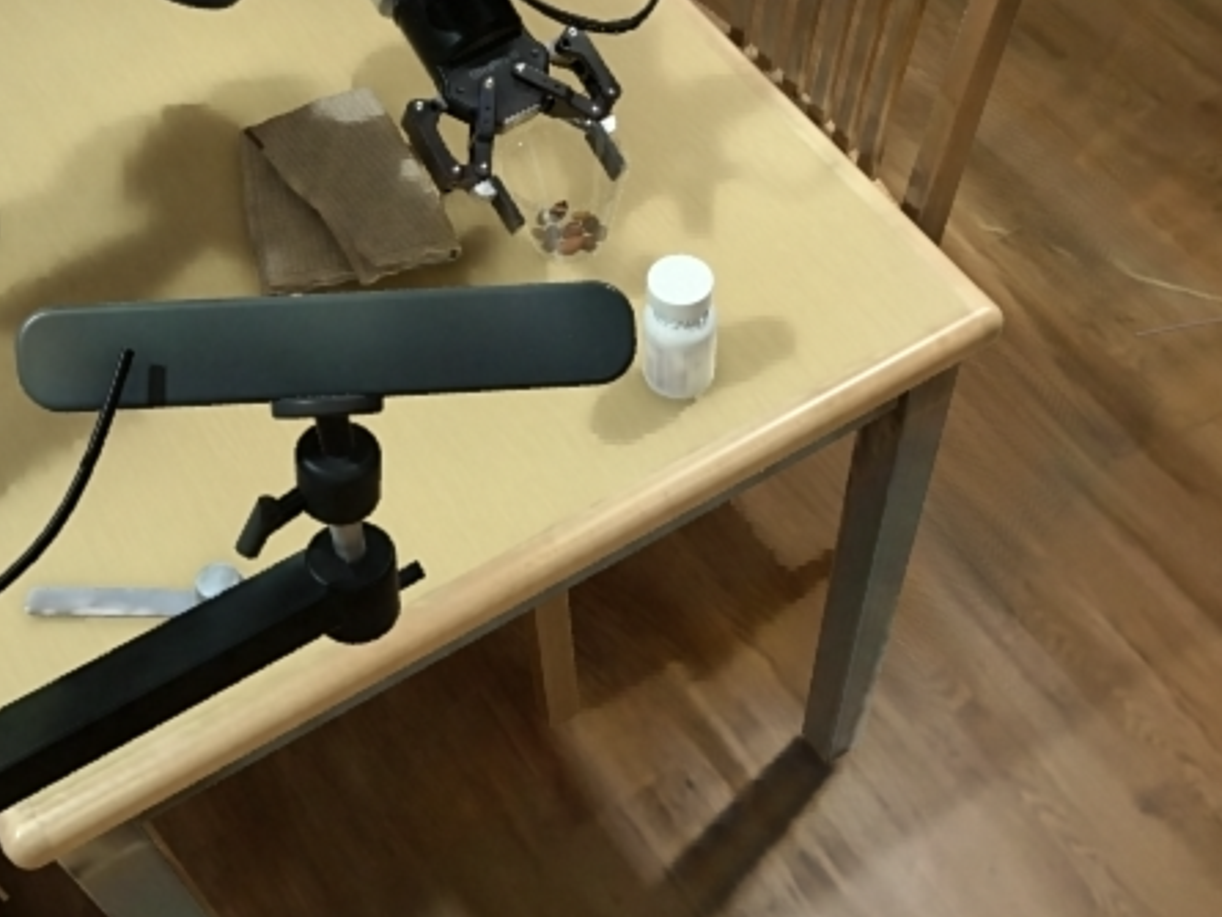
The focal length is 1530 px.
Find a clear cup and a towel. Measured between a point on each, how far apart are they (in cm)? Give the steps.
Clear cup: at (572, 152), depth ~ 106.5 cm
Towel: at (308, 190), depth ~ 113.8 cm
Difference in the image plane ~ 20.3 cm
Depth difference = 113.8 - 106.5 = 7.3 cm
Distance = sqrt(difference in the image plane**2 + depth difference**2) = sqrt(20.3**2 + 7.3**2) = 21.6 cm
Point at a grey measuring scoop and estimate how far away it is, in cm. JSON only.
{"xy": [81, 605], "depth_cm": 97.1}
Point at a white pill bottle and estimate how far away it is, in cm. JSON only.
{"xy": [665, 350], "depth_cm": 103.6}
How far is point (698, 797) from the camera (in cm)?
174.9
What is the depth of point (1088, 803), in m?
1.762
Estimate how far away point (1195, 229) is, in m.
2.256
